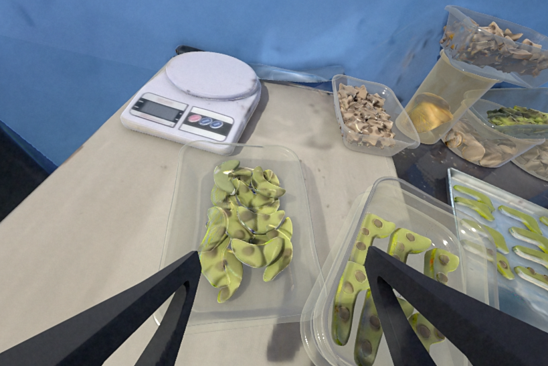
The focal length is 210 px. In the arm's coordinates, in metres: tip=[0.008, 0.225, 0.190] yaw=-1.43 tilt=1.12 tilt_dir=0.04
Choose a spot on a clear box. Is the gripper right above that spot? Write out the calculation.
Clear box: at (483, 48)
Spot straight below the gripper: (259, 295)
Gap right in the picture: about 0.274 m
Gap up in the picture: about 0.301 m
Picture right, in the arm's axes = (cos(yaw), sin(yaw)) = (cos(-1.43), sin(-1.43)) = (0.140, -0.990)
Picture up, in the arm's axes = (-sin(yaw), cos(yaw)) = (0.990, 0.140)
Move = gap right * picture right + gap up * picture up = 0.274 * (0.140, -0.990) + 0.301 * (0.990, 0.140) = (0.336, -0.229) m
Goal = tip + move = (0.008, 0.225) + (0.336, -0.229) = (0.344, -0.004) m
Length of the move = sqrt(0.336^2 + (-0.229)^2) = 0.407 m
Lined up (within 0.02 m)? 0.407 >= 0.02, so no
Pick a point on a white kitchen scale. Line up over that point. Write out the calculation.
White kitchen scale: at (189, 109)
Spot straight below the gripper: (259, 295)
Gap right in the picture: about -0.120 m
Gap up in the picture: about 0.236 m
Picture right, in the arm's axes = (cos(yaw), sin(yaw)) = (cos(-1.43), sin(-1.43)) = (0.140, -0.990)
Picture up, in the arm's axes = (-sin(yaw), cos(yaw)) = (0.990, 0.140)
Move = gap right * picture right + gap up * picture up = -0.120 * (0.140, -0.990) + 0.236 * (0.990, 0.140) = (0.217, 0.152) m
Goal = tip + move = (0.008, 0.225) + (0.217, 0.152) = (0.225, 0.377) m
Length of the move = sqrt(0.217^2 + 0.152^2) = 0.265 m
Lined up already (within 0.02 m)? 0.265 >= 0.02, so no
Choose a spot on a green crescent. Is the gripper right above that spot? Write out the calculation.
Green crescent: at (248, 222)
Spot straight below the gripper: (259, 295)
Gap right in the picture: about -0.018 m
Gap up in the picture: about 0.063 m
Picture right, in the arm's axes = (cos(yaw), sin(yaw)) = (cos(-1.43), sin(-1.43)) = (0.140, -0.990)
Picture up, in the arm's axes = (-sin(yaw), cos(yaw)) = (0.990, 0.140)
Move = gap right * picture right + gap up * picture up = -0.018 * (0.140, -0.990) + 0.063 * (0.990, 0.140) = (0.060, 0.027) m
Goal = tip + move = (0.008, 0.225) + (0.060, 0.027) = (0.068, 0.252) m
Length of the move = sqrt(0.060^2 + 0.027^2) = 0.066 m
Lined up (within 0.02 m)? 0.066 >= 0.02, so no
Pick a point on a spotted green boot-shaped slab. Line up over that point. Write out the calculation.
Spotted green boot-shaped slab: at (402, 249)
Spot straight below the gripper: (259, 295)
Gap right in the picture: about 0.132 m
Gap up in the picture: about 0.040 m
Picture right, in the arm's axes = (cos(yaw), sin(yaw)) = (cos(-1.43), sin(-1.43)) = (0.140, -0.990)
Picture up, in the arm's axes = (-sin(yaw), cos(yaw)) = (0.990, 0.140)
Move = gap right * picture right + gap up * picture up = 0.132 * (0.140, -0.990) + 0.040 * (0.990, 0.140) = (0.058, -0.125) m
Goal = tip + move = (0.008, 0.225) + (0.058, -0.125) = (0.066, 0.100) m
Length of the move = sqrt(0.058^2 + (-0.125)^2) = 0.138 m
Lined up already (within 0.02 m)? 0.138 >= 0.02, so no
